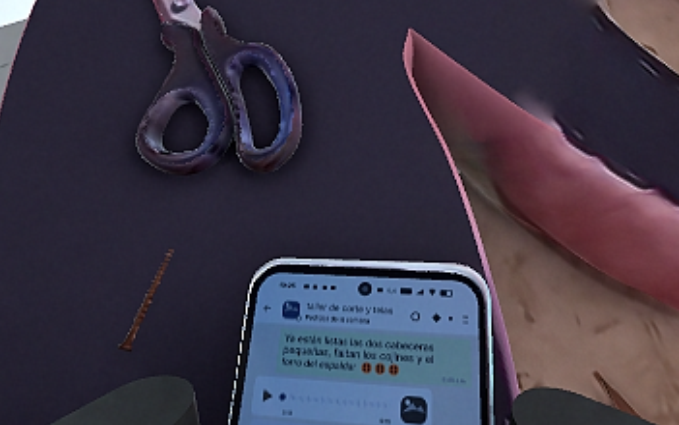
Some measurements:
i need the depth for the dark handled scissors @ 190,74
~20.9 cm
Please tell me whether the point at 165,226 or the point at 265,408 is farther from the camera.
the point at 165,226
Please report the distance between the lens and the point at 49,159.
~20.5 cm
How far does the point at 424,398 lie from the point of view of this shot?
~10.3 cm
Looking at this photo, what's the depth of the point at 128,84?
~22.1 cm
So how far away from us is the point at 532,29 in this picture?
~21.6 cm
